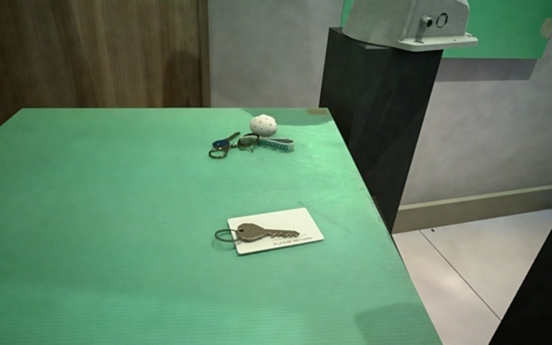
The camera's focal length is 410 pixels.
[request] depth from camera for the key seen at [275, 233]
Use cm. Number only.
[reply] 39.2
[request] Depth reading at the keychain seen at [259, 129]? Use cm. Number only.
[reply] 55.7
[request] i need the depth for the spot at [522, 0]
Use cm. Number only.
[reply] 106.0
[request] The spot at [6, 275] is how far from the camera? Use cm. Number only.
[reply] 34.4
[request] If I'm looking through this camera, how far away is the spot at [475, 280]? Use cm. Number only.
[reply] 123.6
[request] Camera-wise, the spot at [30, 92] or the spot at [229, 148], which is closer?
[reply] spot at [229, 148]
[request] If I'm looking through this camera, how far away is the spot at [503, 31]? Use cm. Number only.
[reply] 109.2
